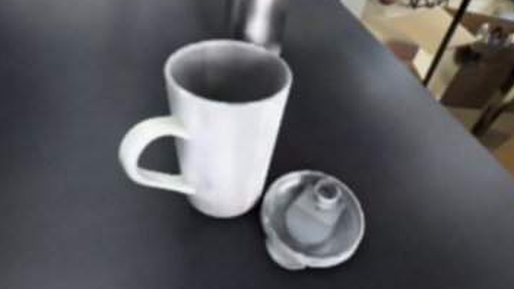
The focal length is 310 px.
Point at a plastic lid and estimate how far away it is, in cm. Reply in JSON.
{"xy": [320, 212], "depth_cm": 27.2}
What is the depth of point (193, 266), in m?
0.230
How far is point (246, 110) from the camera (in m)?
0.184
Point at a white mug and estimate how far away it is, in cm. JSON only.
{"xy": [235, 88], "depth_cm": 26.5}
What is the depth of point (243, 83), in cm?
26.1
